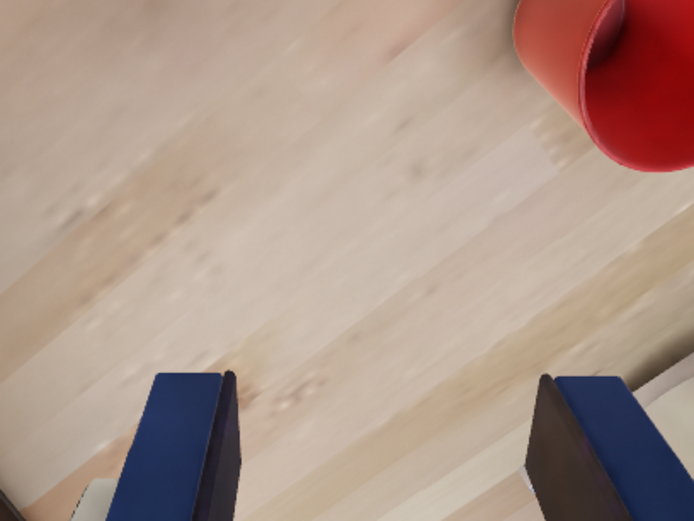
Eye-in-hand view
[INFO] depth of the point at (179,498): 7.3 cm
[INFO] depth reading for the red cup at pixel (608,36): 28.5 cm
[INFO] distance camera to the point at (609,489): 7.8 cm
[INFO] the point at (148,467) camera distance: 7.7 cm
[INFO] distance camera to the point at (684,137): 24.0 cm
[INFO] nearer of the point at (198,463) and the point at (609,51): the point at (198,463)
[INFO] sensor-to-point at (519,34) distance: 26.5 cm
